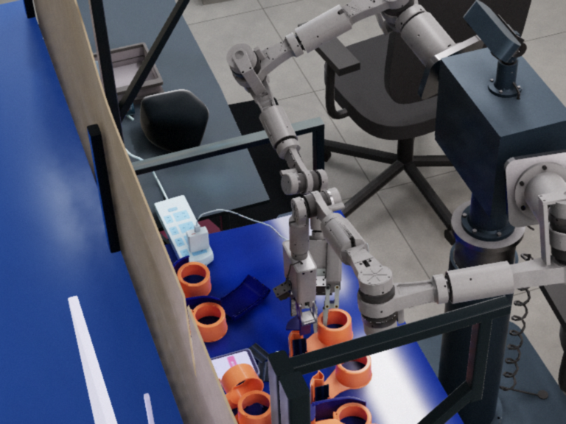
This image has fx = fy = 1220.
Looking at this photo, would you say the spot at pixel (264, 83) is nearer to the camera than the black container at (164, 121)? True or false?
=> True
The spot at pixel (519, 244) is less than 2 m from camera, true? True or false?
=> False
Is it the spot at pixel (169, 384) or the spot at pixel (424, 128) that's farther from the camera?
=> The spot at pixel (424, 128)
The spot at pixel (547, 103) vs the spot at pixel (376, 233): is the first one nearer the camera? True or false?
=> True
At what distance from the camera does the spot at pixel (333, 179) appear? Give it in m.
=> 4.20 m
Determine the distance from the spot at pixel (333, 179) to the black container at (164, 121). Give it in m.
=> 1.18 m
